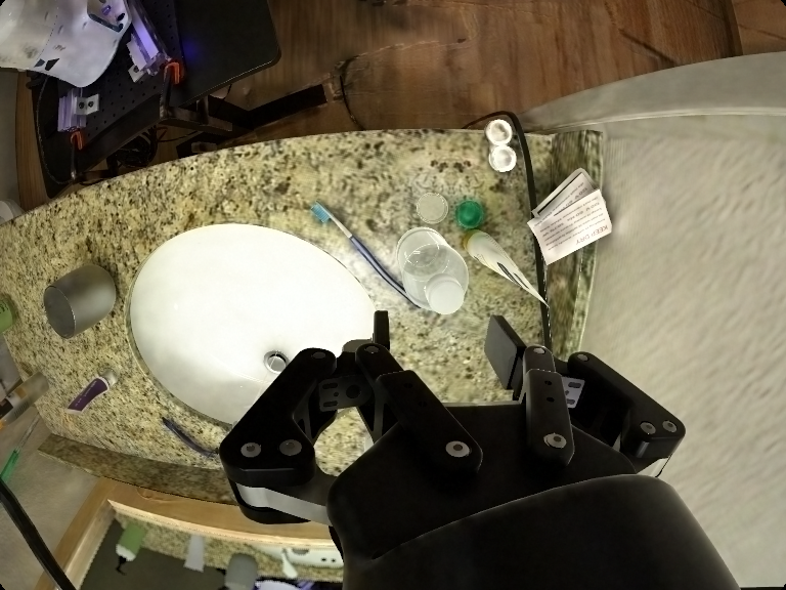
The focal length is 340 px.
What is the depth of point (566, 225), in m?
0.31
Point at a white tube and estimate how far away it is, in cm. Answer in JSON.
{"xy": [492, 254], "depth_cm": 28.7}
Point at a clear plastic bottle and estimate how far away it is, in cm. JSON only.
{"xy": [427, 258], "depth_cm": 27.8}
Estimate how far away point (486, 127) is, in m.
0.35
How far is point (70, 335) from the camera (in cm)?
31.3
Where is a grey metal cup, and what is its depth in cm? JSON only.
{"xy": [83, 309], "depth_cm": 31.2}
